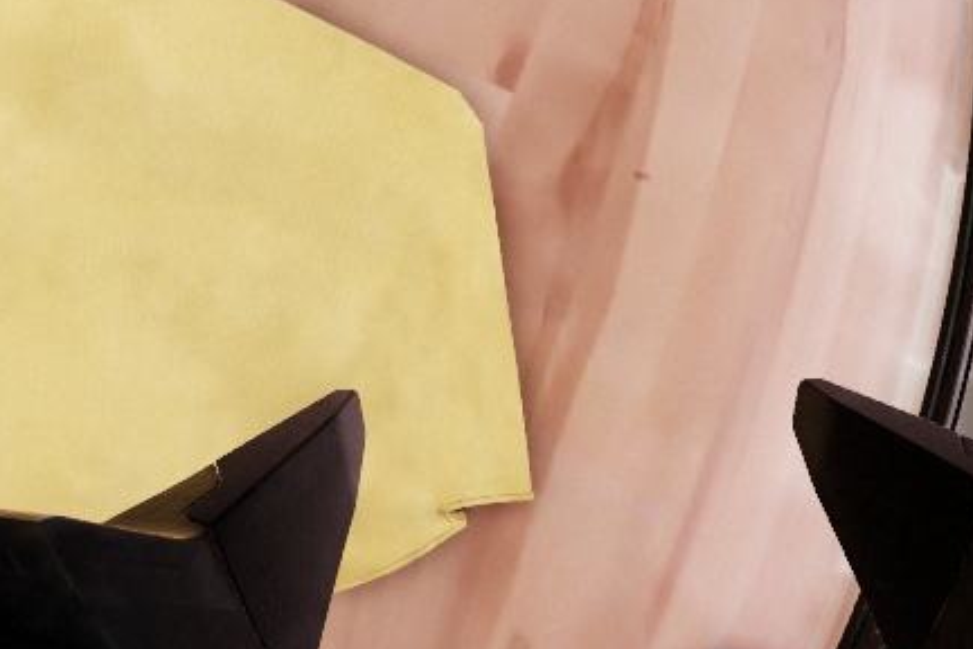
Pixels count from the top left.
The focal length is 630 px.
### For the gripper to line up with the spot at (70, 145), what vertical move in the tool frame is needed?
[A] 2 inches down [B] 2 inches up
[B]

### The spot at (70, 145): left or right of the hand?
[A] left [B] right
[A]

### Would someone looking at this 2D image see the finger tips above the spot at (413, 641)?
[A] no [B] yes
[B]

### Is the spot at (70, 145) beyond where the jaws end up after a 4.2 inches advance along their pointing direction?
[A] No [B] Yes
[A]

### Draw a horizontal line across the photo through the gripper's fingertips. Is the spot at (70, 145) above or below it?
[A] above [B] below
[A]

